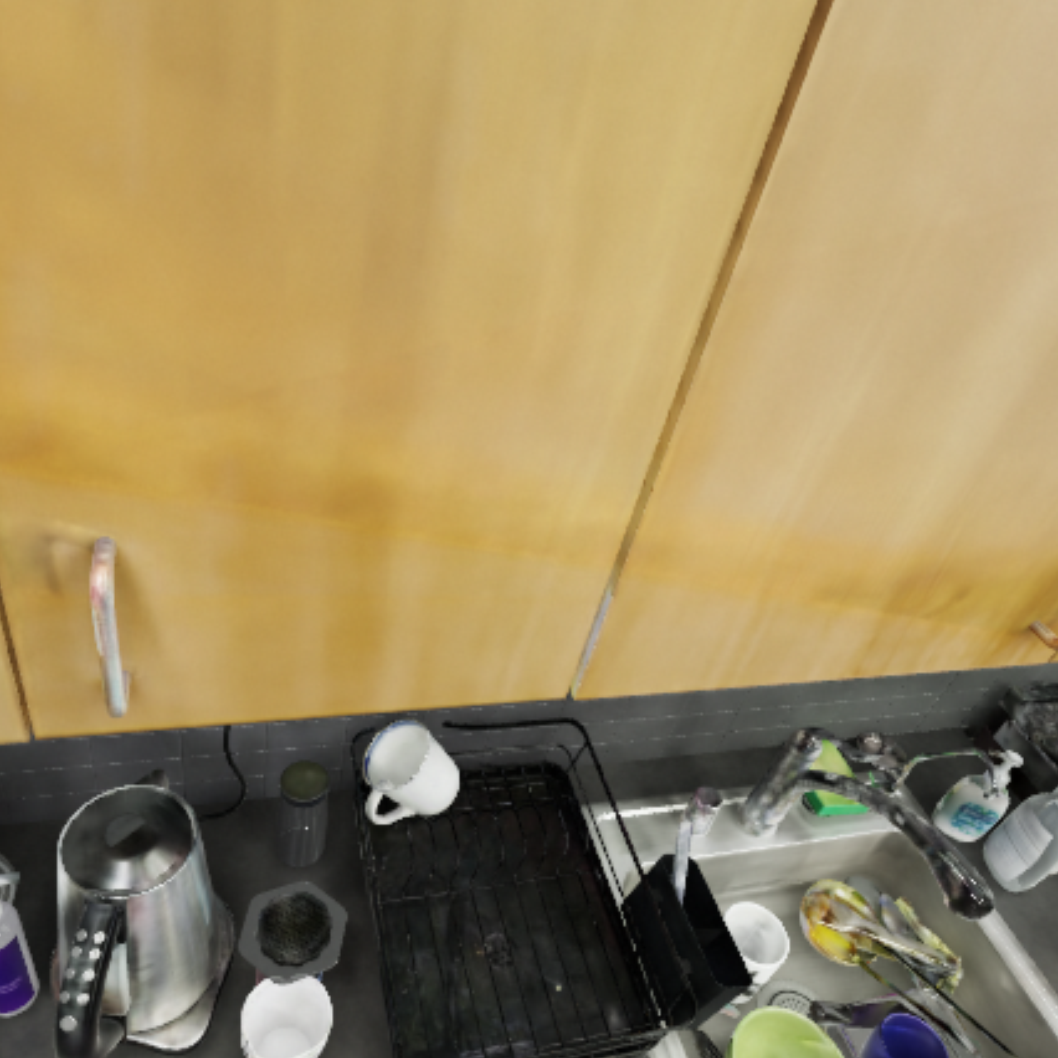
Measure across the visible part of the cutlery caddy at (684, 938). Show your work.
Real size ~ 9.2 cm
Endpoints: (648, 956), (724, 920)
Size in pixels = sqrt((724 - 648)**2 + (956 - 920)**2) = 84 px
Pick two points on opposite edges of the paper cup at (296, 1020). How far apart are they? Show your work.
Real size ~ 8.4 cm
Endpoints: (241, 1024), (332, 1018)
Size in pixels = sqrt((332 - 241)**2 + (1024 - 1018)**2) = 91 px
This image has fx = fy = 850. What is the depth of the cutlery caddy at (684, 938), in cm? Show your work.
Depth = focal length * real size / size in pixels = 850 * 9.2 / 84 = 93.1 cm
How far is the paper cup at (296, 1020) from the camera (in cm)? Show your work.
Depth = focal length * real size / size in pixels = 850 * 8.4 / 91 = 78.5 cm
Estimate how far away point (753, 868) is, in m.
1.185
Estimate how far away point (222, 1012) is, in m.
0.872
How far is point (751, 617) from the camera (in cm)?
59.5
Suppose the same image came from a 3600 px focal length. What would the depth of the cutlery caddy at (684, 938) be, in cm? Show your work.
Depth = focal length * real size / size in pixels = 3600 * 9.2 / 84 = 394.3 cm
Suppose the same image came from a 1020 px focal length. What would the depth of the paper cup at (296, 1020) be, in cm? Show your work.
Depth = focal length * real size / size in pixels = 1020 * 8.4 / 91 = 94.2 cm
